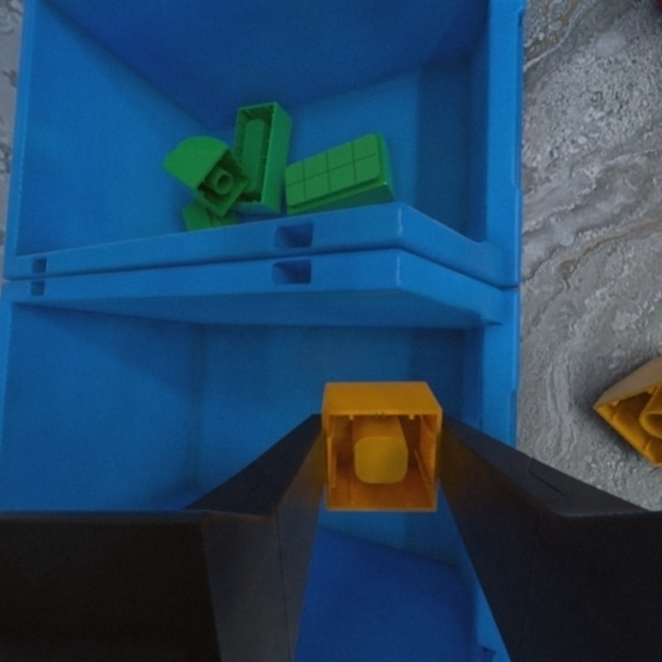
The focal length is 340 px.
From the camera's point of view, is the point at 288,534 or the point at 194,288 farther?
the point at 194,288

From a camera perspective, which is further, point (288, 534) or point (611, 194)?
point (611, 194)

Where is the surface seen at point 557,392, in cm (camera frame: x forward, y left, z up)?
(16.7, -11.3, -3.1)

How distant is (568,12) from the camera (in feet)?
0.57

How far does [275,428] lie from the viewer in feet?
0.75

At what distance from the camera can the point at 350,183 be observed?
0.19m

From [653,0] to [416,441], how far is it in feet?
0.77

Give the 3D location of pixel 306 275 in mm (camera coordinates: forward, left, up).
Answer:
(108, 8, 18)

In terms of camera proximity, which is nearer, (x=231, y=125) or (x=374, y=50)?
(x=374, y=50)

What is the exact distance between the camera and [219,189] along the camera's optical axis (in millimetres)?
208

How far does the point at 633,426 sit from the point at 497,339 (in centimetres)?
8.2

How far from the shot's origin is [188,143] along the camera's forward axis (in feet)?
0.64

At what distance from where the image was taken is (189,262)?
0.11 meters

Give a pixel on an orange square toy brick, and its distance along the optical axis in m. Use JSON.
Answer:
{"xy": [384, 425], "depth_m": 0.097}

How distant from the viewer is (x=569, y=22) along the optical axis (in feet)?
0.57

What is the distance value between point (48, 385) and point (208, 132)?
0.21 m

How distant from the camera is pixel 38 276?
0.15 meters
